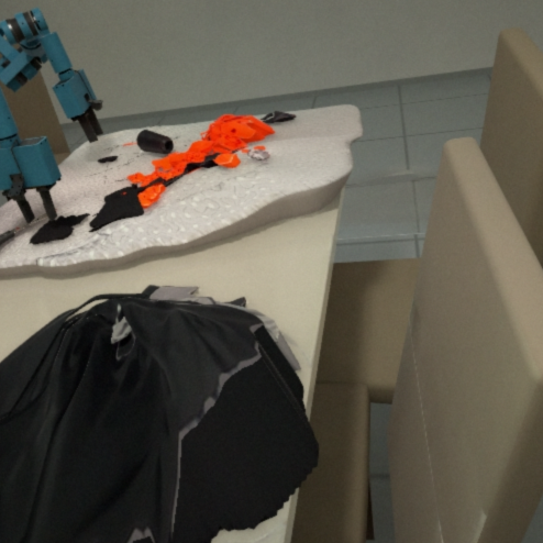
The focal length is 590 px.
Where along the depth axis is the black thread cone @ column 151, row 137, counting from the camera? (in cm) Leave out the unit.
158
Between point column 252, row 151 and the large black garment remnant @ column 110, row 478, what's the distance? (in cm) Leave out the unit.
86
How much is the distance from the black thread cone @ column 151, row 137 to point column 139, row 308? (in cm) Leave out the unit.
83
What's the z-distance of the joined orange rosettes @ column 191, row 155 from the camera? (in cm) Leave out the unit.
146
I want to know how far the joined orange rosettes @ column 191, row 155 is from point column 58, row 245. (in cm) Leave out the unit.
43
